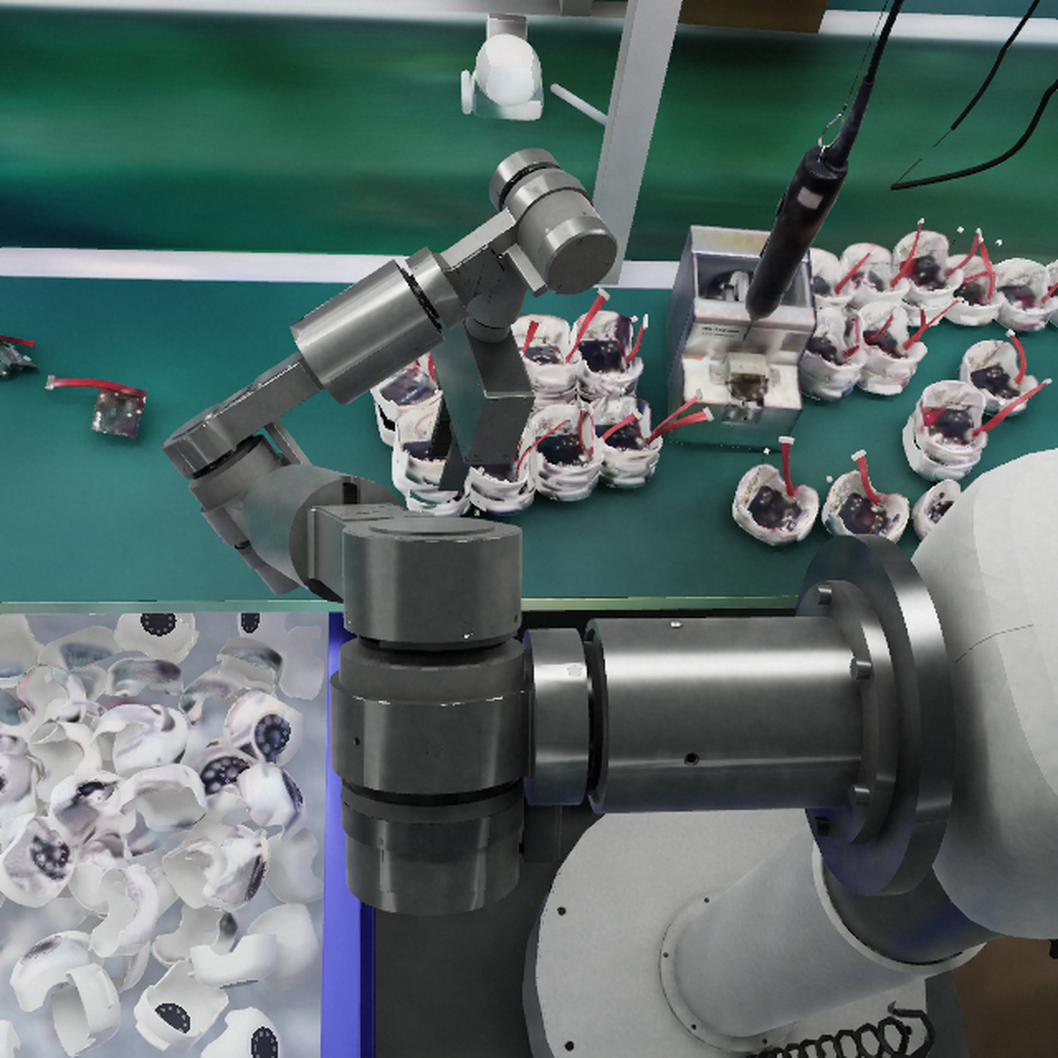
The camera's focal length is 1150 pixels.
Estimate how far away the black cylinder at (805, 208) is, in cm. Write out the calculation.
True size ≈ 4.2 cm
Opposite edges: (782, 196), (824, 219)
Size in the image = sqrt((824 - 782)^2 + (219 - 196)^2) = 48 px
Distance = focal length * true size / size in the image = 1150 * 4.2 / 48 = 100.6 cm
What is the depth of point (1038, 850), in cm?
48.8
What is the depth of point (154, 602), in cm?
114.2
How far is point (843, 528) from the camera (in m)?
1.21
